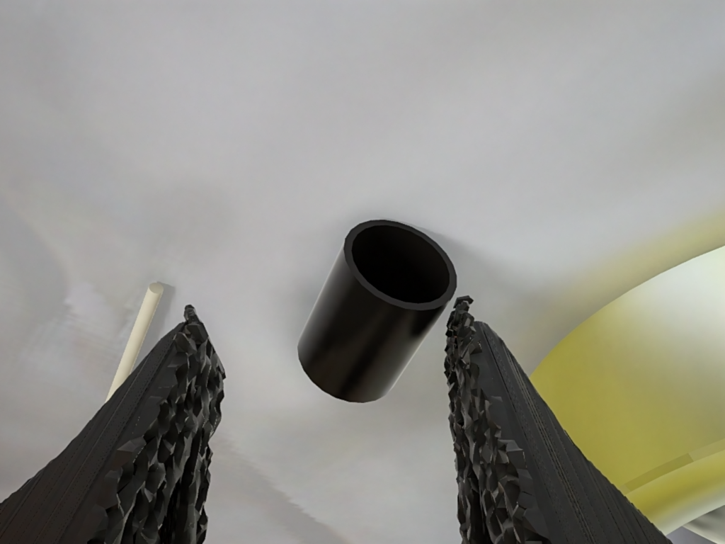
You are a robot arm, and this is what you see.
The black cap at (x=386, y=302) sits 3.9 inches from the camera.
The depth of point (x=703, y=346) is 4.2 inches.
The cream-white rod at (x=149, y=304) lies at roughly 4.7 inches from the camera.
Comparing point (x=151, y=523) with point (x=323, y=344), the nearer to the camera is point (x=151, y=523).
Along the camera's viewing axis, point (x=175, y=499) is 3.7 inches out.
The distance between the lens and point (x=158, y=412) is 3.2 inches.
